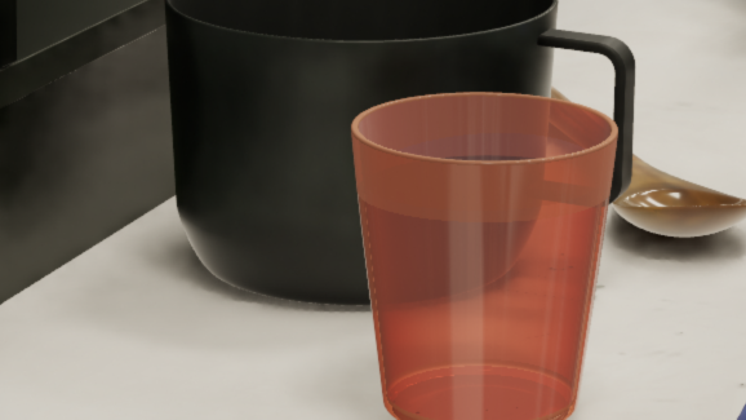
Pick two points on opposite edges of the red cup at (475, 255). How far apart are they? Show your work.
Physical size ≈ 6.6 cm
Endpoints: (365, 255), (601, 255)
Size in pixels = 601 - 365 = 236 px
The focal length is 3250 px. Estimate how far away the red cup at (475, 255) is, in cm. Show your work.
Depth = focal length * physical size / size in pixels = 3250 * 6.6 / 236 = 90.9 cm
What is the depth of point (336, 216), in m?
1.003
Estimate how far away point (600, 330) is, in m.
1.004
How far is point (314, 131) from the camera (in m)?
0.996
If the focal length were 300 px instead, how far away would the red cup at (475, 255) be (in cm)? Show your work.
Depth = focal length * physical size / size in pixels = 300 * 6.6 / 236 = 8.4 cm
